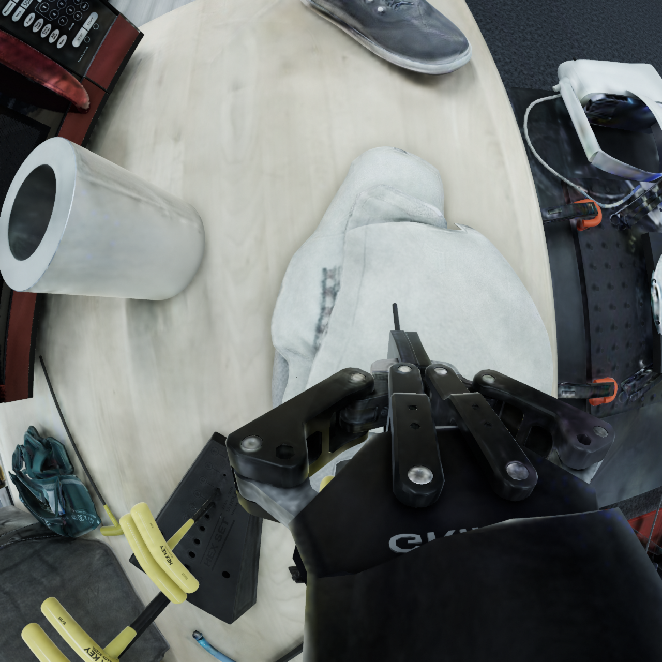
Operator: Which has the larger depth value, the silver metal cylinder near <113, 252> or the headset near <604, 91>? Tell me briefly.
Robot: The headset sits farther back.
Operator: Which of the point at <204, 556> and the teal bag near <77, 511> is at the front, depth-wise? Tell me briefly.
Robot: It looks like the point at <204, 556> is nearer.
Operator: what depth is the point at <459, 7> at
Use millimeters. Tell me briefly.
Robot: Approximately 236 millimetres.
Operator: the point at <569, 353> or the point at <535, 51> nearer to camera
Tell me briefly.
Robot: That would be the point at <569, 353>.
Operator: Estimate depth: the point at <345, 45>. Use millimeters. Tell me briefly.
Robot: 260 millimetres from the camera.
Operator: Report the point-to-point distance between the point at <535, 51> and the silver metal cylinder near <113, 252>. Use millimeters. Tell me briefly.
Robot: roughly 1730 millimetres
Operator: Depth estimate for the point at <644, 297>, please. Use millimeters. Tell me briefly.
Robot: That's 307 millimetres.
